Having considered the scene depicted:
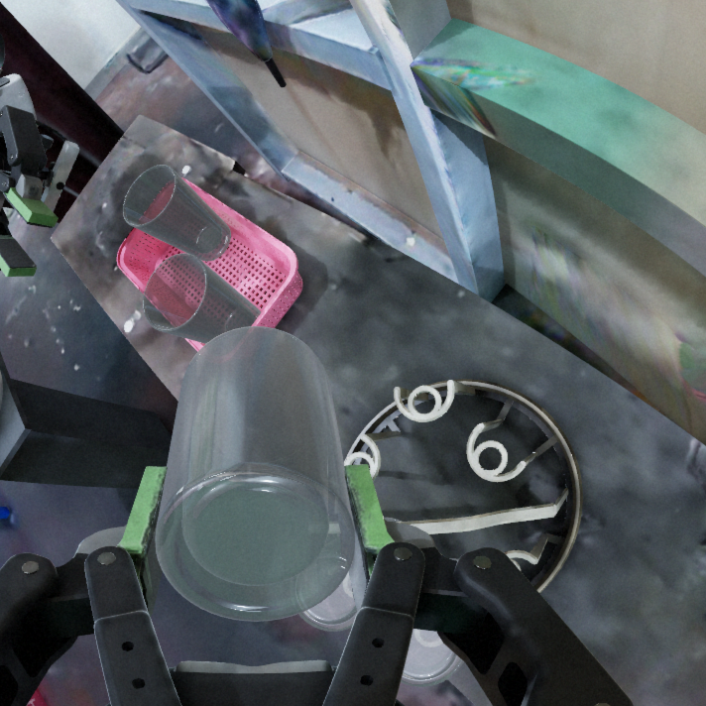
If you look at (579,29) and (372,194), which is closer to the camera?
(579,29)

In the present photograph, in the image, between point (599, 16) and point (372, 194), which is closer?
point (599, 16)

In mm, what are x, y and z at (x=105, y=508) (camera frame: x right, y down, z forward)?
(-628, 421, 1107)

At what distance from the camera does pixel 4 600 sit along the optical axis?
7.7 cm

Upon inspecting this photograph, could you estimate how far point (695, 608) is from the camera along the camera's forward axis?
0.307 meters

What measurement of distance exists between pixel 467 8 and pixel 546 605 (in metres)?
0.360

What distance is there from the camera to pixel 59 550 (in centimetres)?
112.8

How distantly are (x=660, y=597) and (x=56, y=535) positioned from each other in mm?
1413

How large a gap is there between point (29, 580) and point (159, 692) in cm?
4.5

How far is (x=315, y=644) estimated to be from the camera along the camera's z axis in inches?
34.00

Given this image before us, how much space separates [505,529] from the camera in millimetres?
384

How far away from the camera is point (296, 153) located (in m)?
1.089

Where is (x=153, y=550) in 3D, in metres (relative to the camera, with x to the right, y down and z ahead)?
(-0.050, 0.053, 0.111)

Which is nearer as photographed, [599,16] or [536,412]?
[599,16]

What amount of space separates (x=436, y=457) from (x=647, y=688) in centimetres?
30.0

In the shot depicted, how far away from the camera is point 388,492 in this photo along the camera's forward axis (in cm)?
42.4

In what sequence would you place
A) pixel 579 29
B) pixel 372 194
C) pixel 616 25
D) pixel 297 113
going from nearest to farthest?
pixel 616 25 < pixel 579 29 < pixel 297 113 < pixel 372 194

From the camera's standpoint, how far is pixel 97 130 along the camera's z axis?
704mm

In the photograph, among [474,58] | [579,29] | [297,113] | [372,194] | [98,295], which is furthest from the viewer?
[372,194]

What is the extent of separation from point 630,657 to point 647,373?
0.434 m

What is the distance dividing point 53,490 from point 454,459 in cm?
126.5

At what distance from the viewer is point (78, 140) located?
680 mm

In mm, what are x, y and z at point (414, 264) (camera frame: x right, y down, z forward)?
(61, -85, 466)
